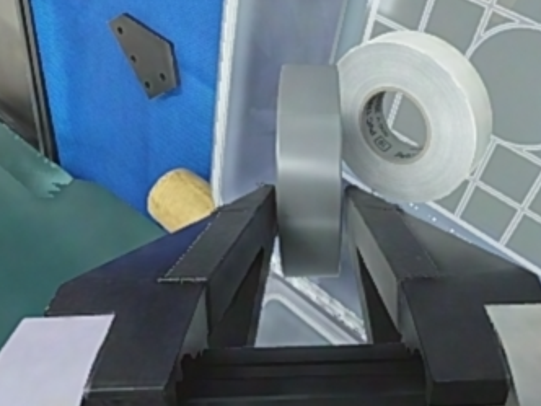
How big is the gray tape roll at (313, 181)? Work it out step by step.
Actual size ≈ 6.8 cm
Edges: (308, 65), (308, 276)
Apparent size = 276 - 65 = 211 px
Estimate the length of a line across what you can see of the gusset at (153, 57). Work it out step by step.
Actual size ≈ 5.4 cm
Edges: (130, 14), (171, 89)
Apparent size = √((171 - 130)² + (89 - 14)²) = 85 px
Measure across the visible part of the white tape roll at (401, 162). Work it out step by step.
Actual size ≈ 7.3 cm
Edges: (411, 31), (420, 201)
Apparent size = √((420 - 411)² + (201 - 31)²) = 170 px
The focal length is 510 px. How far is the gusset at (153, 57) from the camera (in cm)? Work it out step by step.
Distance = focal length × actual size / apparent size = 510 × 5.4 / 85 = 32.4 cm
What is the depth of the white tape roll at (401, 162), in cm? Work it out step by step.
Distance = focal length × actual size / apparent size = 510 × 7.3 / 170 = 21.9 cm
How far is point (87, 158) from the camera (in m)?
0.453
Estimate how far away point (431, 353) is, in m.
0.075
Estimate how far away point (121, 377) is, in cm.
7.1
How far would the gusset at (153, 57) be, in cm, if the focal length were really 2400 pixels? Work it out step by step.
Distance = focal length × actual size / apparent size = 2400 × 5.4 / 85 = 152.5 cm
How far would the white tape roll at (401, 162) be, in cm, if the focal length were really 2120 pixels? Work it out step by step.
Distance = focal length × actual size / apparent size = 2120 × 7.3 / 170 = 91.0 cm
